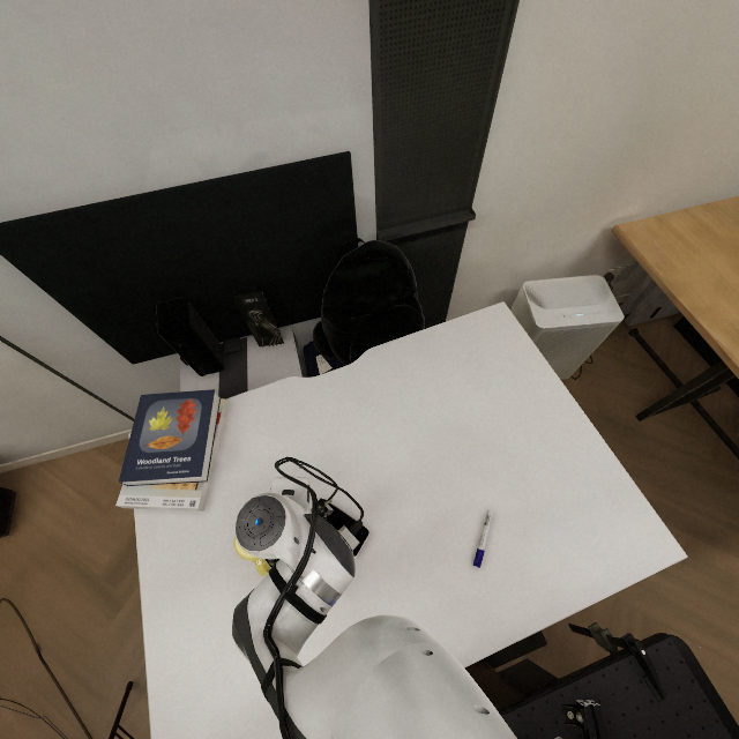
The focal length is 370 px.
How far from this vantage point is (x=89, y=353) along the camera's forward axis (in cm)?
125.9

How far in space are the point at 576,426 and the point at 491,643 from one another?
56.4cm

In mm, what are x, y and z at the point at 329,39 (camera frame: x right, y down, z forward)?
(-78, -643, 728)

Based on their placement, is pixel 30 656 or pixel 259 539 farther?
pixel 30 656

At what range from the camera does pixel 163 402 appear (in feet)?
3.300

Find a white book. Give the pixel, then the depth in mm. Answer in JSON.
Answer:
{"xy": [134, 499], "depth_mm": 930}

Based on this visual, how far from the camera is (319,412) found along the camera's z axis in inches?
41.51

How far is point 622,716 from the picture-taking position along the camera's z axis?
2.236 ft

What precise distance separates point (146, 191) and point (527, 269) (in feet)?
4.546

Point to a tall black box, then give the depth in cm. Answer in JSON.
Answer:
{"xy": [192, 336], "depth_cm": 112.9}

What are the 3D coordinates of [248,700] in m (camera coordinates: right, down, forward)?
(-0.246, 0.674, 0.760)

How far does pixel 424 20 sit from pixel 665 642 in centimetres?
131.6

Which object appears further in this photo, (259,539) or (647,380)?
(647,380)

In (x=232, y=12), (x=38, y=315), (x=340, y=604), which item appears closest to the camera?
(x=232, y=12)

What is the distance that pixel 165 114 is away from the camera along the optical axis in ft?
2.479

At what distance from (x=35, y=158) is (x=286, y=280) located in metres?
0.632

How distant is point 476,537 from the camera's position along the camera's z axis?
886 millimetres

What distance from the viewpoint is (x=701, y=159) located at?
131.8 cm

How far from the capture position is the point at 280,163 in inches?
35.50
